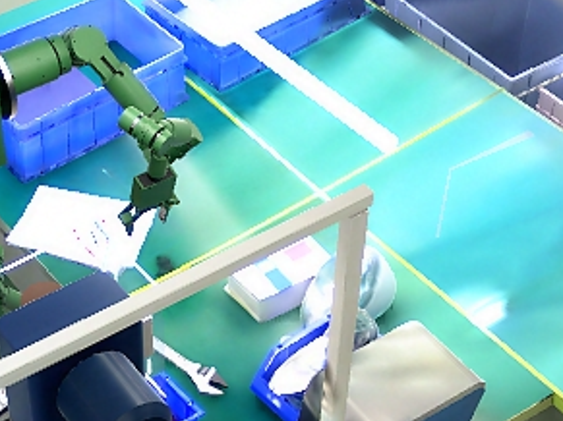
Query: Determine whether the blue bin near (x=291, y=420) or the point at (x=486, y=153) is closer to the camera.
1) the blue bin near (x=291, y=420)
2) the point at (x=486, y=153)
Result: 1) the blue bin near (x=291, y=420)
Query: In this picture, how far from the camera is the point at (x=235, y=298)?
1) 0.4 m
2) 1.7 m
3) 3.3 m
4) 0.9 m
Result: 3) 3.3 m
Query: Give the 3D distance separating the blue bin near (x=291, y=420) and the point at (x=438, y=391).
1) 1.0 m
2) 0.3 m
3) 0.6 m
Result: 2) 0.3 m
Query: Identify the one closer to the camera: the point at (x=140, y=342) or the point at (x=502, y=348).
1) the point at (x=502, y=348)
2) the point at (x=140, y=342)
Result: 2) the point at (x=140, y=342)
Query: Estimate the true distance between the point at (x=235, y=298) and the point at (x=502, y=348).
1) 0.6 m
2) 1.9 m
3) 0.4 m
4) 1.1 m
Result: 1) 0.6 m
Query: depth of the point at (x=438, y=391)
1) 2.9 m
2) 4.2 m
Result: 1) 2.9 m
Query: Quick one: depth of the point at (x=35, y=234)?
1) 3.5 m
2) 5.5 m
Result: 1) 3.5 m
